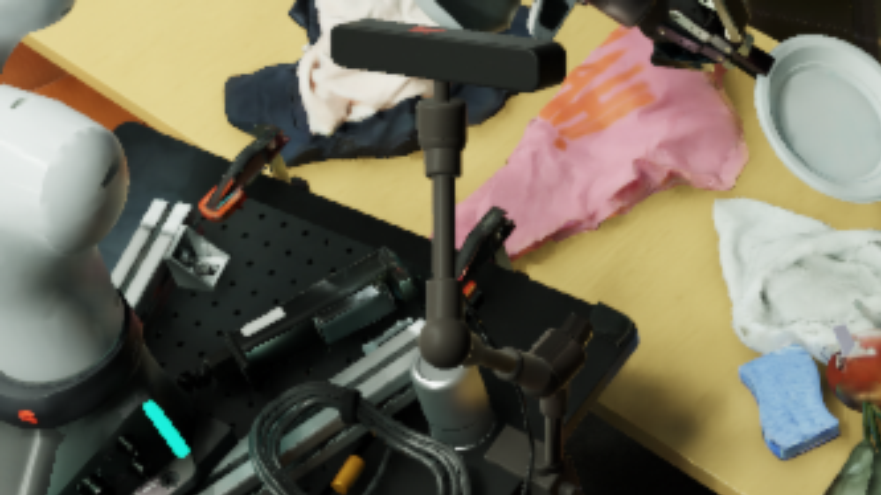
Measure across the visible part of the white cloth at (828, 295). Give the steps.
Physical size ≈ 12.3 cm
Edge pixels: (818, 359), (840, 230)
Apparent size = sqrt((840 - 818)^2 + (359 - 230)^2) = 131 px
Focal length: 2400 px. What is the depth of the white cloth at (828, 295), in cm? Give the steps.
Depth = focal length * physical size / apparent size = 2400 * 12.3 / 131 = 225.3 cm
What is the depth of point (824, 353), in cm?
219.5
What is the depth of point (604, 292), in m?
2.317
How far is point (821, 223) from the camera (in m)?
2.318
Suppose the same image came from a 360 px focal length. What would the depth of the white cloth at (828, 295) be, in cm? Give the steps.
Depth = focal length * physical size / apparent size = 360 * 12.3 / 131 = 33.8 cm
